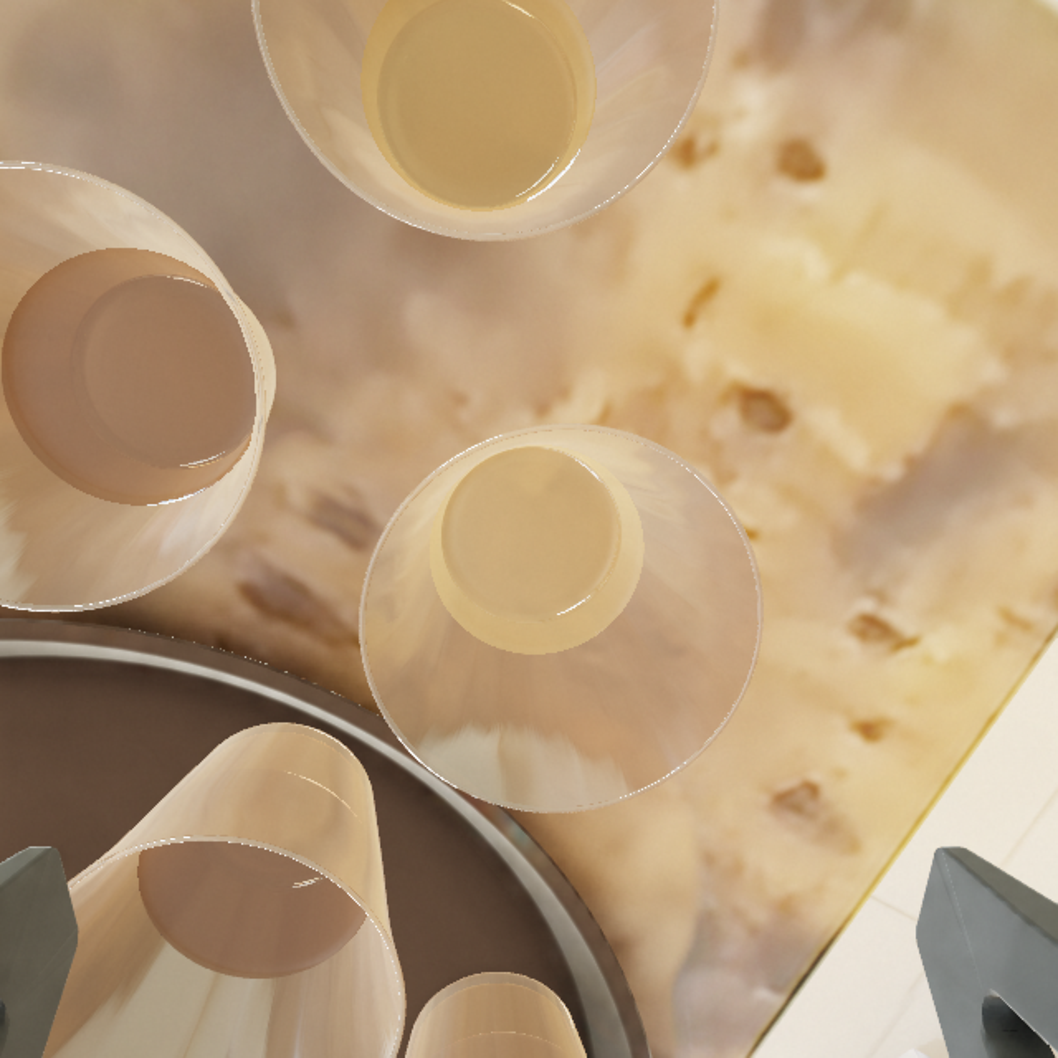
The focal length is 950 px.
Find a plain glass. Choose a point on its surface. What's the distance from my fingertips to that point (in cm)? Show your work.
Where the fingertips would meet: at (500, 889), depth ~ 10.6 cm
Plain glass: at (615, 625), depth ~ 24.2 cm
Ahead = object depth - fingertip depth = 24.2 - 10.6 = 13.6 cm
Right of the fingertips ~ 2.5 cm
Down from the fingertips ~ -1.6 cm
Total distance = sqrt(ahead**2 + right**2 + down**2) = sqrt(13.6**2 + 2.5**2 + (-1.6)**2) = 13.9 cm
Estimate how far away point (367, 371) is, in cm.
25.0
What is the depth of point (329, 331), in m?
0.247
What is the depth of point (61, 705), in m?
0.260
